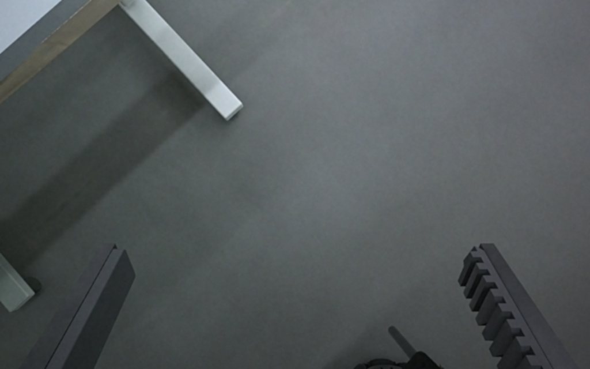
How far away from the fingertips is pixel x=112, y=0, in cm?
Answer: Around 36.9 cm to pixel x=112, y=0.
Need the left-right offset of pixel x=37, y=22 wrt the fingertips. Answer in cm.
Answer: 22.6 cm to the left to line up with pixel x=37, y=22.
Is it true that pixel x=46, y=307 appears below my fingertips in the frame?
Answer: Yes.
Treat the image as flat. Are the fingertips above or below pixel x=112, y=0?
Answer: The fingertips appear below pixel x=112, y=0 in the image.
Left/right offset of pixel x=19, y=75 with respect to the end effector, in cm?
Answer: Estimate: 26.4 cm to the left.
